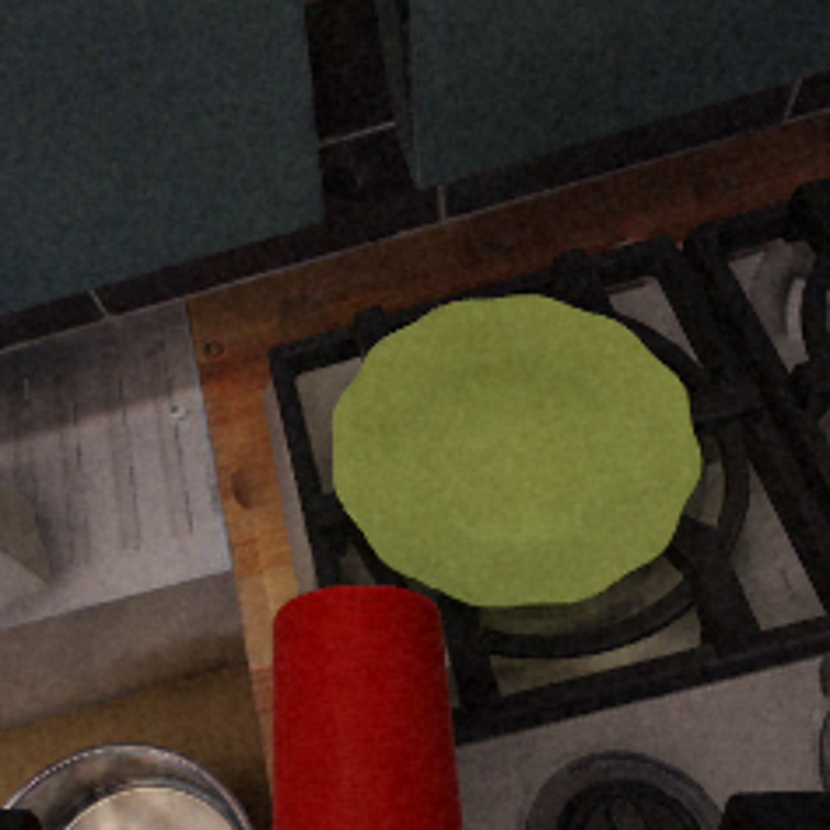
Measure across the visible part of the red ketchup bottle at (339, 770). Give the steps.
Actual span ≈ 3.3 cm
Edges: (274, 770), (457, 770)
Span in the image = 457 - 274 = 183 px
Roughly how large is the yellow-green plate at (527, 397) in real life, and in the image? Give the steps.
Actual span ≈ 9.7 cm
Edges: (332, 451), (700, 451)
Span in the image = 700 - 332 = 368 px
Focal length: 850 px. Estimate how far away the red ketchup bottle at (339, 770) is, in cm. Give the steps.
Depth = focal length · actual span / span in the image = 850 · 3.3 / 183 = 15.3 cm
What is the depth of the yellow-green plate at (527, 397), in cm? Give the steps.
Depth = focal length · actual span / span in the image = 850 · 9.7 / 368 = 22.4 cm
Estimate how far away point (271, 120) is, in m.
0.220
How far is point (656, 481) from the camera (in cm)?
22.1
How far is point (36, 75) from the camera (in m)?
0.191
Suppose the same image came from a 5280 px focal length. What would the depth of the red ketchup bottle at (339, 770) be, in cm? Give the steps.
Depth = focal length · actual span / span in the image = 5280 · 3.3 / 183 = 95.2 cm
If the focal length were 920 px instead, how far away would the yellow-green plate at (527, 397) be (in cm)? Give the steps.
Depth = focal length · actual span / span in the image = 920 · 9.7 / 368 = 24.2 cm
